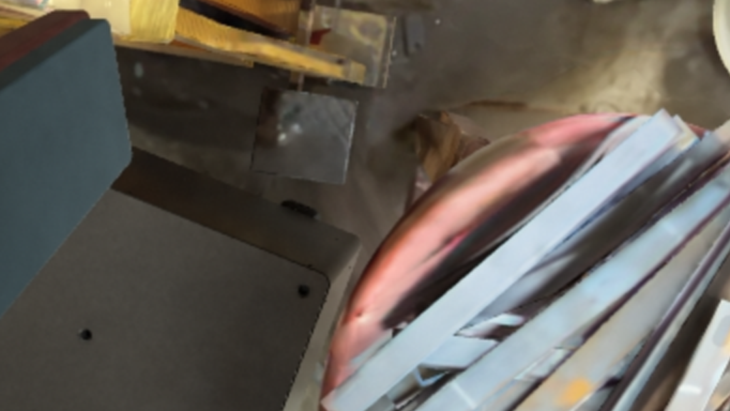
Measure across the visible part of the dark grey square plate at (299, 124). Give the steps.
True size ~ 11.5 cm
Opposite edges: (257, 118), (352, 133)
Size in pixels = sqrt((352 - 257)**2 + (133 - 118)**2) = 96 px
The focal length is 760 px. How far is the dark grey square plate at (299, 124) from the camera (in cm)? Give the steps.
Depth = focal length * true size / size in pixels = 760 * 11.5 / 96 = 91.0 cm
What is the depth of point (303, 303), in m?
0.649
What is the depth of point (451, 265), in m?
0.508
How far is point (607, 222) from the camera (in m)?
0.462
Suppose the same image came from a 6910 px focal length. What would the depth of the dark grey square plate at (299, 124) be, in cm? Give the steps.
Depth = focal length * true size / size in pixels = 6910 * 11.5 / 96 = 827.8 cm
